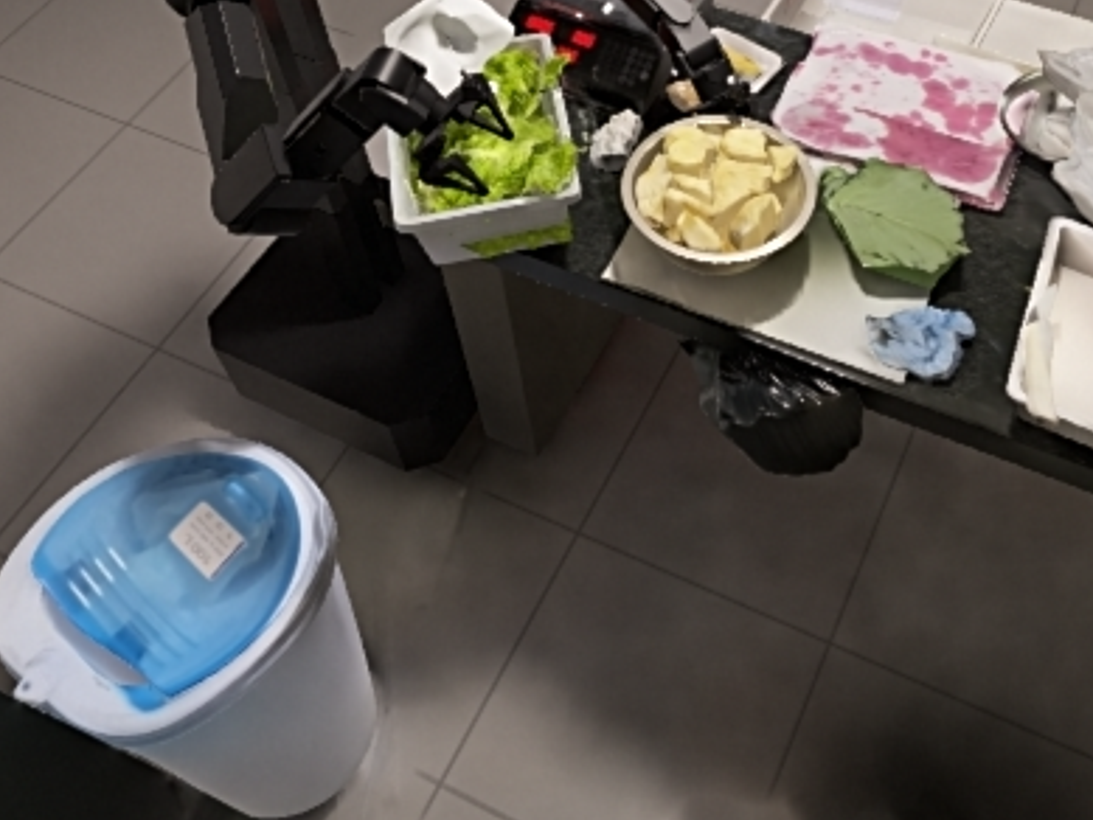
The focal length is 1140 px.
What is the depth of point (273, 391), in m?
2.642
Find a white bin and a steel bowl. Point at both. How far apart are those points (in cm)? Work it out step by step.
White bin: pixel (178, 554), depth ≈ 175.1 cm
Steel bowl: pixel (796, 192), depth ≈ 179.3 cm
Difference in the image plane ≈ 110.4 cm
Depth difference = 179.3 - 175.1 = 4.2 cm
Distance = sqrt(difference in the image plane^2 + depth difference^2) = sqrt(110.4^2 + 4.2^2) = 110.5 cm
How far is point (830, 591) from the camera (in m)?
2.500
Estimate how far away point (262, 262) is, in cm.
273.9
